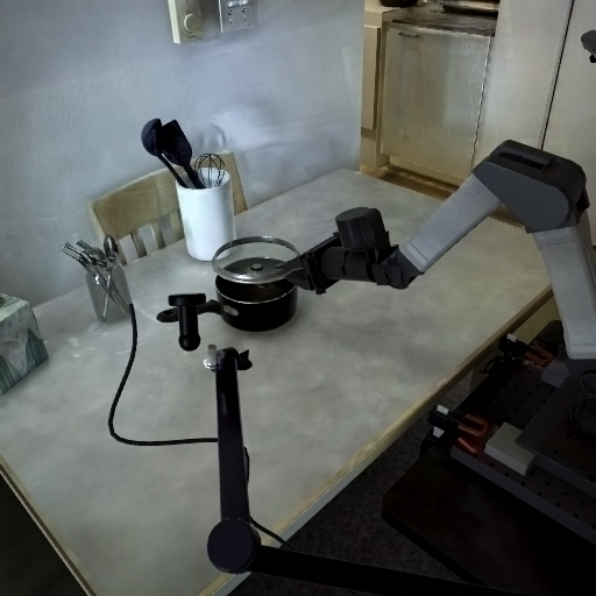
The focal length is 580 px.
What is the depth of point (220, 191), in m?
1.258
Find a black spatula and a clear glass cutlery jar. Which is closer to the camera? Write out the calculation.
Black spatula: at (175, 141), depth ≈ 129.5 cm
Clear glass cutlery jar: at (105, 282), depth ≈ 110.4 cm
Depths: 110.4 < 129.5
Closer to the camera: clear glass cutlery jar
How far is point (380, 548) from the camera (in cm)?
156.5
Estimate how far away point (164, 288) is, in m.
1.268
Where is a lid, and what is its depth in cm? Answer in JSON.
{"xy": [263, 255], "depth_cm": 115.6}
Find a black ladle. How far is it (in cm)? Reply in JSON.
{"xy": [153, 128], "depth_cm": 119.9}
